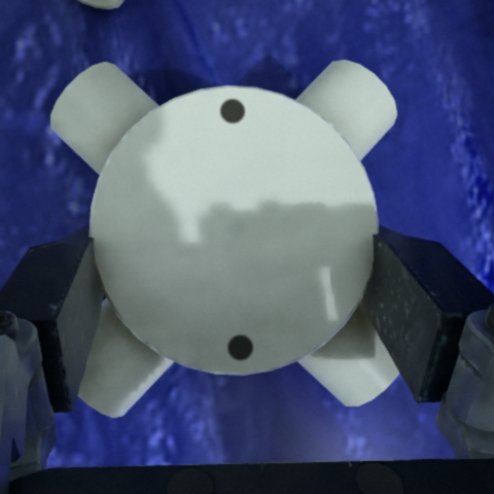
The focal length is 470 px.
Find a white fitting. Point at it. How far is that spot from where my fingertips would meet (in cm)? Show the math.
Where the fingertips would meet: pixel (225, 218), depth ≈ 13.6 cm
White fitting: pixel (218, 234), depth ≈ 10.6 cm
Ahead = object depth - fingertip depth = 10.6 - 13.6 = -3.0 cm
Right of the fingertips ≈ -0.2 cm
Down from the fingertips ≈ 0.5 cm
Distance = √(ahead² + right² + down²) = √((-3.0)² + (-0.2)² + 0.5²) = 3.0 cm
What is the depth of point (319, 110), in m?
0.119
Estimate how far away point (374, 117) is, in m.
0.121
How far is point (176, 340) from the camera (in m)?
0.104
